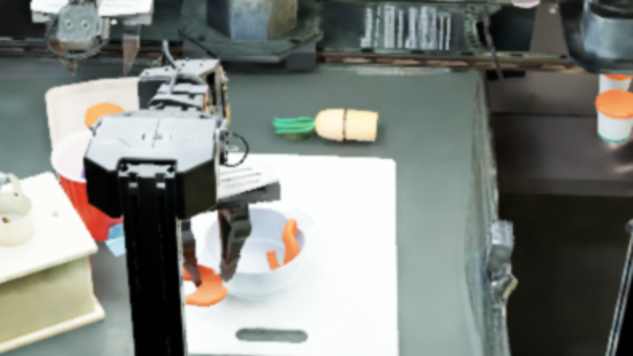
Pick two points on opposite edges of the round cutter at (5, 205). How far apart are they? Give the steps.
True size ≈ 8.3 cm
Opposite edges: (0, 172), (12, 246)
Size in pixels = √((12 − 0)² + (246 − 172)²) = 75 px
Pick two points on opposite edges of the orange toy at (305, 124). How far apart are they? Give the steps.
True size ≈ 9.5 cm
Opposite edges: (274, 124), (344, 124)
Size in pixels = 344 − 274 = 70 px
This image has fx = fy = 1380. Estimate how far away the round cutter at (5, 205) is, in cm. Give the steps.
Depth = focal length × true size ÷ size in pixels = 1380 × 8.3 ÷ 75 = 152.7 cm
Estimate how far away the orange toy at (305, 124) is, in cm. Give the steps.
Depth = focal length × true size ÷ size in pixels = 1380 × 9.5 ÷ 70 = 187.3 cm
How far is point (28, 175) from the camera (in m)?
1.771
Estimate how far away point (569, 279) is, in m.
2.377
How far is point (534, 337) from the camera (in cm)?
247.0
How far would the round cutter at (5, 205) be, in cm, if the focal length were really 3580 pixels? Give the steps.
Depth = focal length × true size ÷ size in pixels = 3580 × 8.3 ÷ 75 = 396.2 cm
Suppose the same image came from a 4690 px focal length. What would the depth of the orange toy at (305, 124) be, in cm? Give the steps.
Depth = focal length × true size ÷ size in pixels = 4690 × 9.5 ÷ 70 = 636.5 cm
